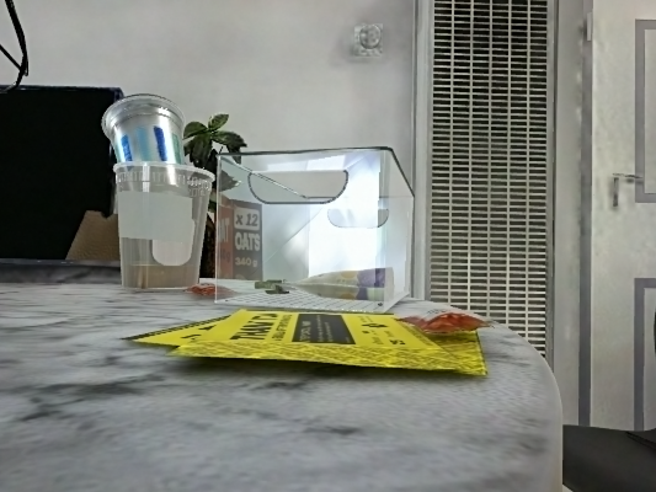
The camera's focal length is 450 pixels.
Checking the yellow packet at x=303, y=332 against the clear plastic cup at x=163, y=220, the farther from the camera turns out to be the clear plastic cup.
Checking the red sauce packet at x=426, y=319 against the clear container at x=271, y=225, the farther from the camera turns out to be the clear container.
Checking pixel x=312, y=47 against pixel x=369, y=421, the farther from the camera turns out to be pixel x=312, y=47.
Checking pixel x=133, y=38 against pixel x=79, y=317, the farther from the camera turns out to be pixel x=133, y=38.
Checking pixel x=625, y=206 against pixel x=283, y=413, the farther from the camera turns out to be pixel x=625, y=206.
The camera is separated from pixel x=155, y=20 by 139.6 centimeters.
